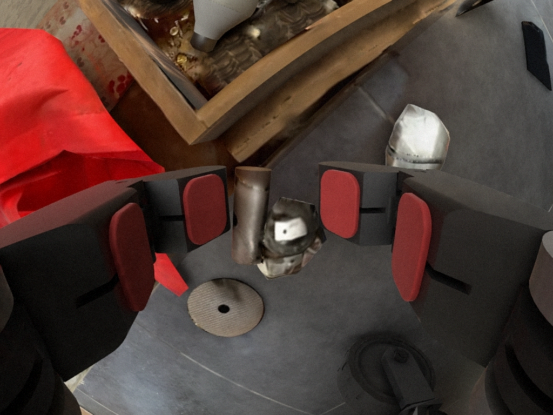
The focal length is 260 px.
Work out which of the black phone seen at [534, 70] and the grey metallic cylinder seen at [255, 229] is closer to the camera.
The grey metallic cylinder is in front.
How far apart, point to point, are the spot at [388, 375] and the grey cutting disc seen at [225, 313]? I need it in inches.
Around 8.8 inches.
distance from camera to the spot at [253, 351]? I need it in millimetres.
Approximately 339 millimetres.
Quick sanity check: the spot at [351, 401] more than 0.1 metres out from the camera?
yes
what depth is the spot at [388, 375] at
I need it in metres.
0.246 metres from the camera.
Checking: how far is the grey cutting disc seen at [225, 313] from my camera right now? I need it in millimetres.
310 millimetres from the camera.
